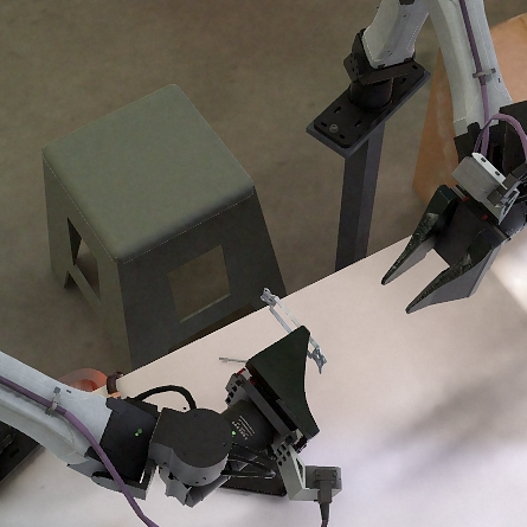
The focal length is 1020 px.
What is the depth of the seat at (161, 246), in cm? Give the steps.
Actual size ~ 46.1 cm
Endpoints: (99, 118), (202, 329)
Size in pixels = sqrt((202 - 99)**2 + (329 - 118)**2) = 235 px
Distance from the camera = focal length * actual size / size in pixels = 1020 * 46.1 / 235 = 200.1 cm
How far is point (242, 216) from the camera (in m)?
1.875
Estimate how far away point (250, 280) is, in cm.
203.9
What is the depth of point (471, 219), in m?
1.037
